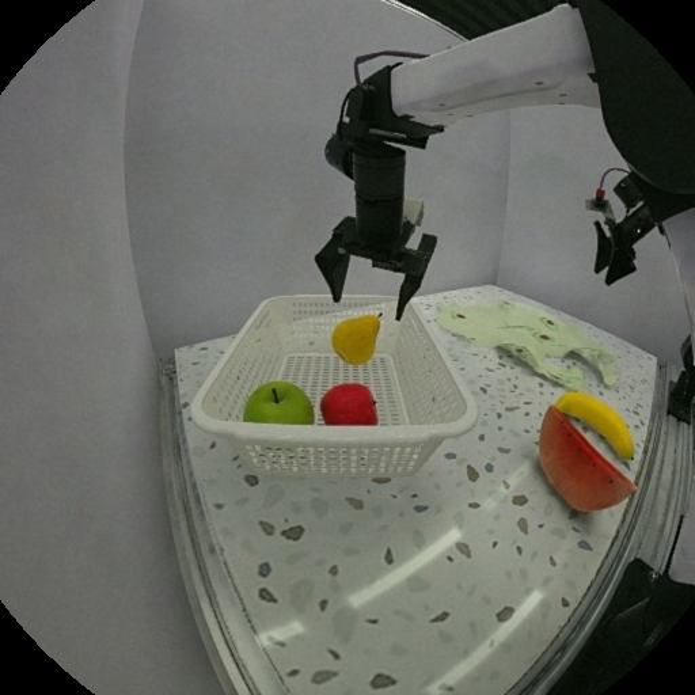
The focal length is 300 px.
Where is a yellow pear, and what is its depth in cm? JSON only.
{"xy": [360, 348], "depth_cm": 45.3}
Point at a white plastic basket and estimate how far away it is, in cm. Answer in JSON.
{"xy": [296, 439], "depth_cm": 21.3}
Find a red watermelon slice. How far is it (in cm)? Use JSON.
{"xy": [591, 487], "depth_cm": 21.0}
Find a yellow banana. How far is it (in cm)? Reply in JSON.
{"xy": [612, 425], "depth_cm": 29.7}
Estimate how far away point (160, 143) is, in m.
0.383
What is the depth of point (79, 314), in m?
0.181
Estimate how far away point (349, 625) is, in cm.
16.0
